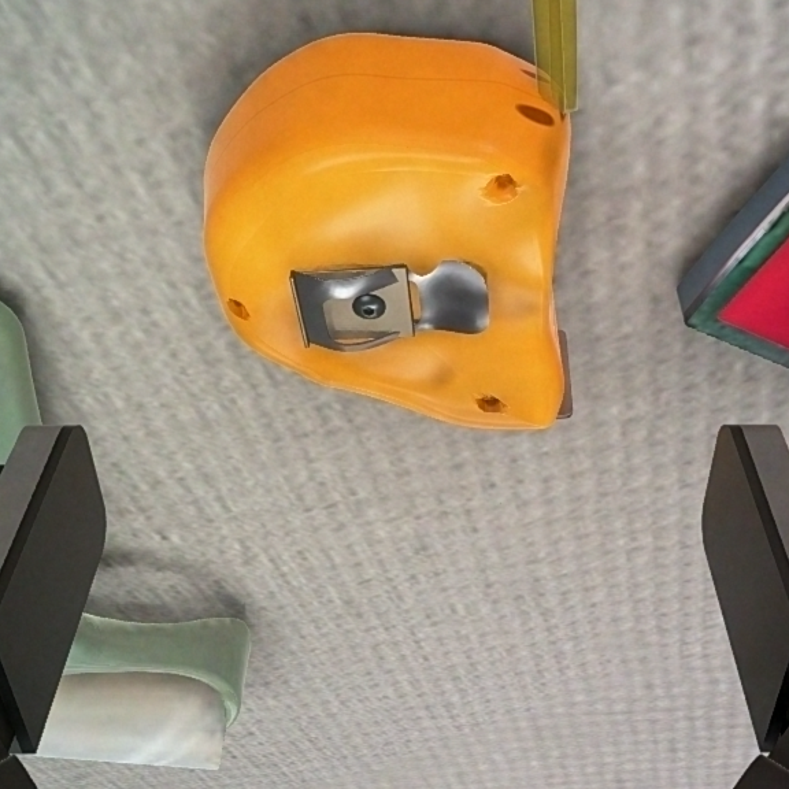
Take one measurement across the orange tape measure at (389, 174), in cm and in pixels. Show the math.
Physical span ≈ 6.8 cm
Endpoints: (386, 401), (392, 35)
Span in the image = √((392 − 386)² + (401 − 35)²) = 366 px
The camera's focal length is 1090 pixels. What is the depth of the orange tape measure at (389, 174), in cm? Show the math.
Depth = focal length × physical span / span in the image = 1090 × 6.8 / 366 = 20.3 cm
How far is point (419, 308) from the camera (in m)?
0.194
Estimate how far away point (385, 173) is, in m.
0.173
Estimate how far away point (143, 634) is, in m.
0.324
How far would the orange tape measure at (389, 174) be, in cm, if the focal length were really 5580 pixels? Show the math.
Depth = focal length × physical span / span in the image = 5580 × 6.8 / 366 = 103.7 cm
